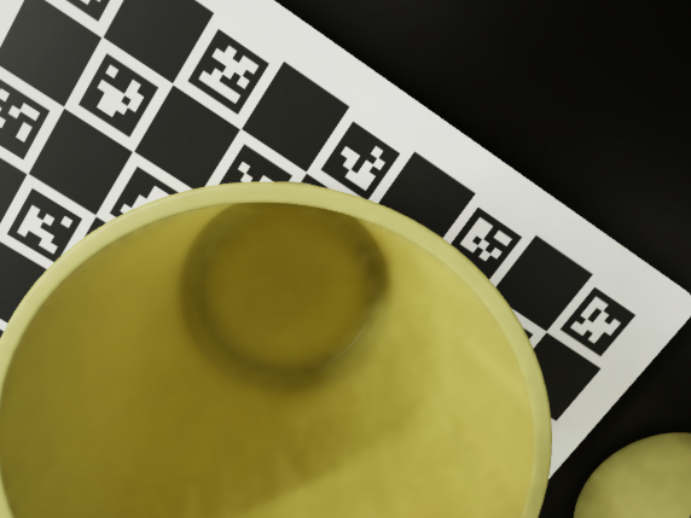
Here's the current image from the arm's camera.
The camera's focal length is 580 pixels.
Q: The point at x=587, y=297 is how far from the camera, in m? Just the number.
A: 0.163
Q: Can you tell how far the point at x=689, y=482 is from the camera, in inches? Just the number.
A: 6.2
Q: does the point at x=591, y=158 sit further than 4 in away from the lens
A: Yes
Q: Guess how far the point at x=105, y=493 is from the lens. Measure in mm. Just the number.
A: 99
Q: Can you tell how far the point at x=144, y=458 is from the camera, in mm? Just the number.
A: 112
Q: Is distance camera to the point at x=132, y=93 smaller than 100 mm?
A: No
